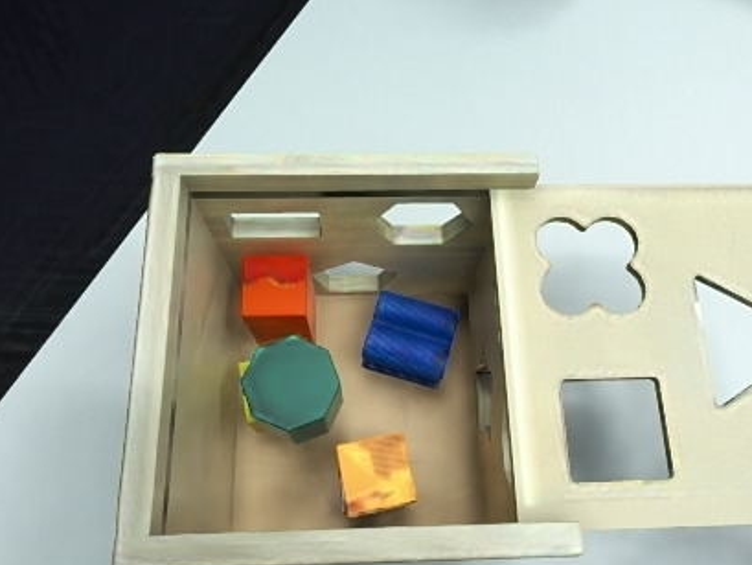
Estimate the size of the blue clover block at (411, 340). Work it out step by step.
Physical size ≈ 3.9 cm
Endpoints: (369, 328), (450, 351)
Apparent size = sqrt((450 - 369)^2 + (351 - 328)^2) = 84 px
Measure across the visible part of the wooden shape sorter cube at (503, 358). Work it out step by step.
Physical size ≈ 13.8 cm
Endpoints: (496, 153), (511, 559)
Apparent size = sqrt((511 - 496)^2 + (559 - 153)^2) = 406 px
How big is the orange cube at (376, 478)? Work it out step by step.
Physical size ≈ 2.9 cm
Endpoints: (368, 438), (383, 511)
Apparent size = sqrt((383 - 368)^2 + (511 - 438)^2) = 75 px
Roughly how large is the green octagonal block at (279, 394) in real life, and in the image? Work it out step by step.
Physical size ≈ 3.7 cm
Endpoints: (248, 405), (337, 375)
Apparent size = sqrt((337 - 248)^2 + (405 - 375)^2) = 94 px
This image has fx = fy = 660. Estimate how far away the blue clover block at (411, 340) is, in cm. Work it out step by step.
Depth = focal length * physical size / apparent size = 660 * 3.9 / 84 = 30.6 cm
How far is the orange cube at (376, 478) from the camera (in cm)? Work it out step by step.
Depth = focal length * physical size / apparent size = 660 * 2.9 / 75 = 25.5 cm
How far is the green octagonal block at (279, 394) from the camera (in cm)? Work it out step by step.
Depth = focal length * physical size / apparent size = 660 * 3.7 / 94 = 26.0 cm
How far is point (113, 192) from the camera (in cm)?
119.7
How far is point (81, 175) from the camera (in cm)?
120.5
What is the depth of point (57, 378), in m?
0.347
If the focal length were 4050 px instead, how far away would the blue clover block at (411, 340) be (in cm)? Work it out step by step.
Depth = focal length * physical size / apparent size = 4050 * 3.9 / 84 = 188.0 cm
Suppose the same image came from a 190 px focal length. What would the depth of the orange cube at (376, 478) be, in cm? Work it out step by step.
Depth = focal length * physical size / apparent size = 190 * 2.9 / 75 = 7.3 cm
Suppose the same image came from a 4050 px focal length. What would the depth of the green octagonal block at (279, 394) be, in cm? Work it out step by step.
Depth = focal length * physical size / apparent size = 4050 * 3.7 / 94 = 159.4 cm
